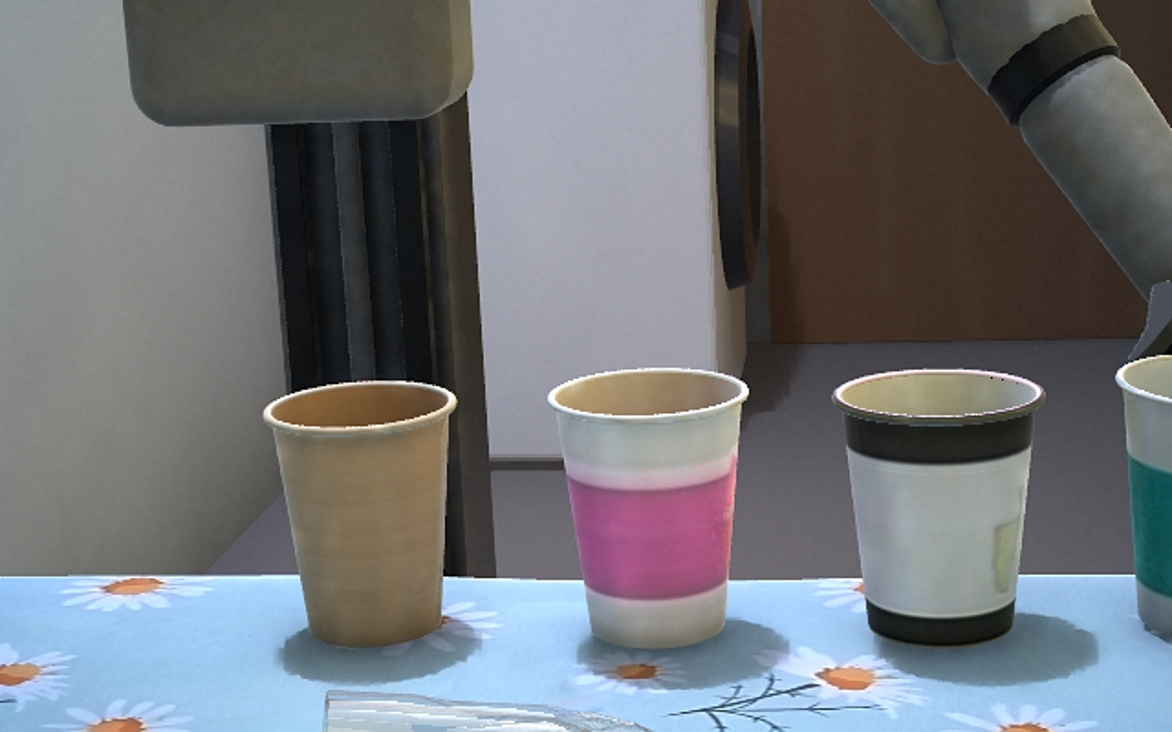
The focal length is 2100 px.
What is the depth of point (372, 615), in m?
0.799
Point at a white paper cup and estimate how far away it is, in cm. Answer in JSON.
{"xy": [641, 423], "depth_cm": 75.8}
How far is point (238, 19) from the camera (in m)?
1.048
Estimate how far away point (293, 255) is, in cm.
119.2
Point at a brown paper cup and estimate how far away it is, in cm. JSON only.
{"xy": [343, 531], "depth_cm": 78.9}
